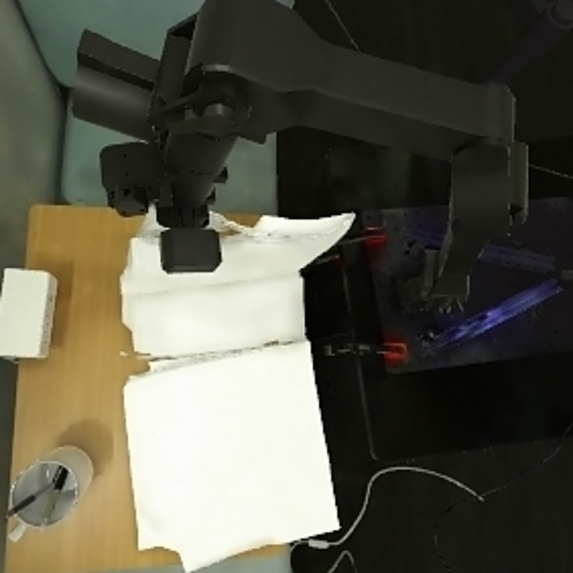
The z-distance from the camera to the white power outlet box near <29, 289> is 536 mm.
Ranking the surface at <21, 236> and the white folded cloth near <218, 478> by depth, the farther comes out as the surface at <21, 236>.
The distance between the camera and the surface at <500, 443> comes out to 716 mm.
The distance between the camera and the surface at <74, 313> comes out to 620 mm.
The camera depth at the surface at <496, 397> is 736 mm.
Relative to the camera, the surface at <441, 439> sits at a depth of 687 mm.
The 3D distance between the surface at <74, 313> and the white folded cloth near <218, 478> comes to 399 mm.
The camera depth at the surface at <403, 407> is 682 mm.
